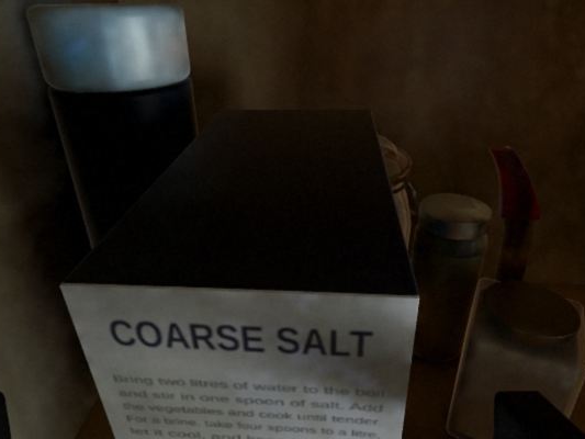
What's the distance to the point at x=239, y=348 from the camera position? 86 millimeters
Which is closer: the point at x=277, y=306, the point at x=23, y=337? the point at x=277, y=306
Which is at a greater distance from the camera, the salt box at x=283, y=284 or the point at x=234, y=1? the point at x=234, y=1
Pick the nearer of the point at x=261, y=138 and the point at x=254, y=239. the point at x=254, y=239
